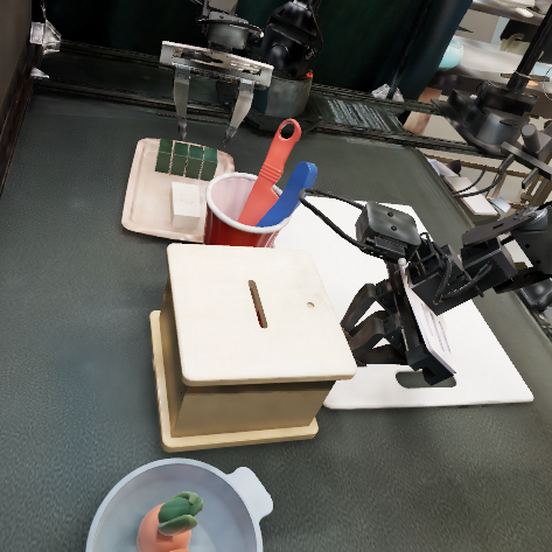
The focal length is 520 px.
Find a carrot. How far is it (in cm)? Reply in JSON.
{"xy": [169, 524], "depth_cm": 33.9}
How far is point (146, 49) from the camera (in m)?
1.083
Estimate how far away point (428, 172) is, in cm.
100.7
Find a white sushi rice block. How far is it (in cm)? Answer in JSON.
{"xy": [190, 201], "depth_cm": 69.5}
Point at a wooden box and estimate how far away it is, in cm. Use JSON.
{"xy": [221, 374], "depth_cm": 39.9}
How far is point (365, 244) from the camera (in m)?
0.415
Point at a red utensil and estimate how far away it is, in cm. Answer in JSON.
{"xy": [277, 152], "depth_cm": 60.6}
